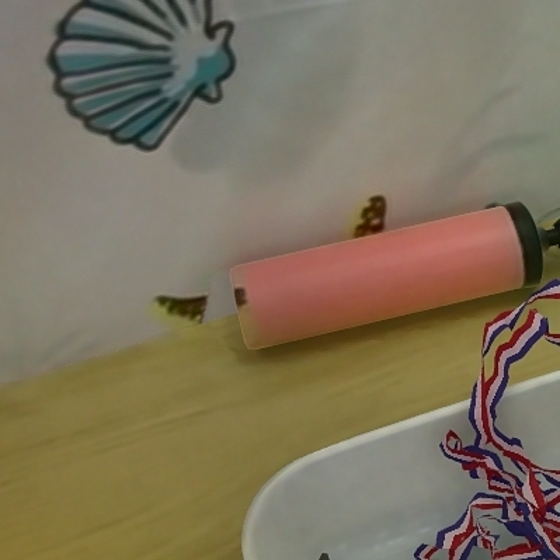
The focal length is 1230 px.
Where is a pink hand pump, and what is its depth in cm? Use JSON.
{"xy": [312, 288], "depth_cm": 68.0}
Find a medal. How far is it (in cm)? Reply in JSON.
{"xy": [484, 459], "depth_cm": 57.4}
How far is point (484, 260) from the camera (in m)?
0.693
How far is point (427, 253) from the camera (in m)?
0.690
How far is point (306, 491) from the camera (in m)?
0.576
